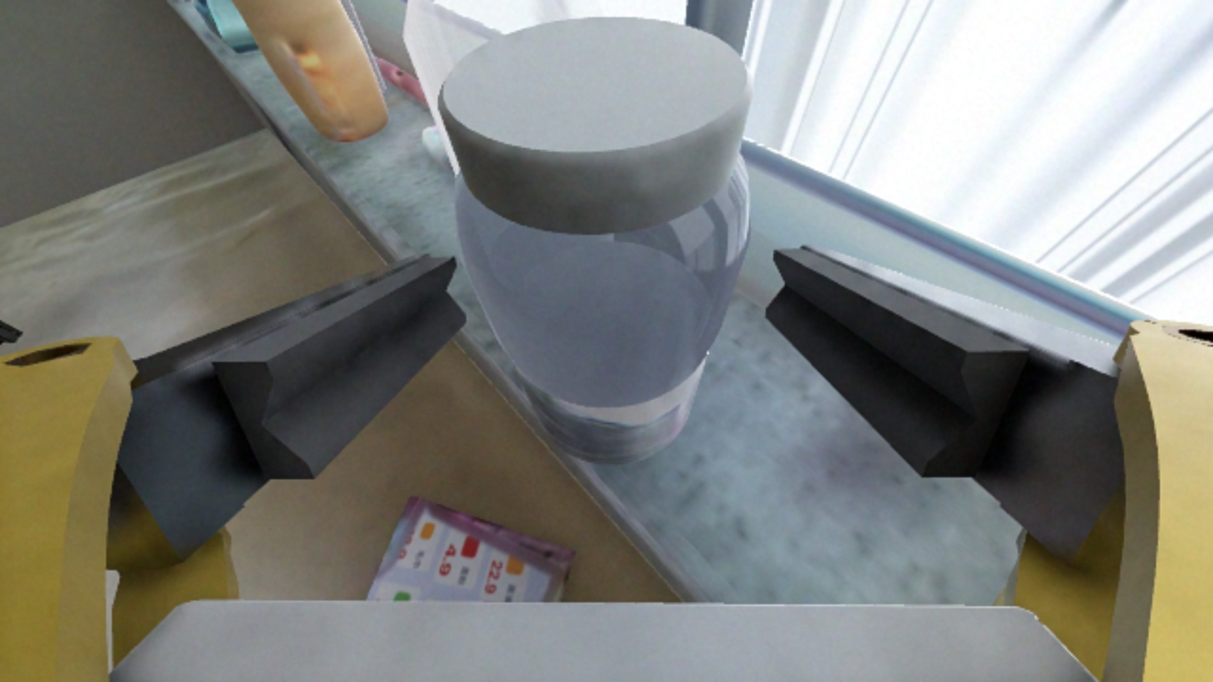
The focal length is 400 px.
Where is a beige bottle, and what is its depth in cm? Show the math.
Location: (336, 91)
Endpoints: (279, 81), (357, 36)
Size in the image = sqrt((357 - 279)^2 + (81 - 36)^2) = 90 px
Actual size ≈ 6.0 cm
Distance from the camera = focal length * actual size / size in the image = 400 * 6.0 / 90 = 26.7 cm
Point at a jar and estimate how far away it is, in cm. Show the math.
Location: (615, 364)
Endpoints: (487, 320), (727, 307)
Size in the image = sqrt((727 - 487)^2 + (320 - 307)^2) = 240 px
Actual size ≈ 5.7 cm
Distance from the camera = focal length * actual size / size in the image = 400 * 5.7 / 240 = 9.5 cm
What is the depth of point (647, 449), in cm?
14.7
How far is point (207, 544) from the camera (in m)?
0.052
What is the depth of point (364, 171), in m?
0.287
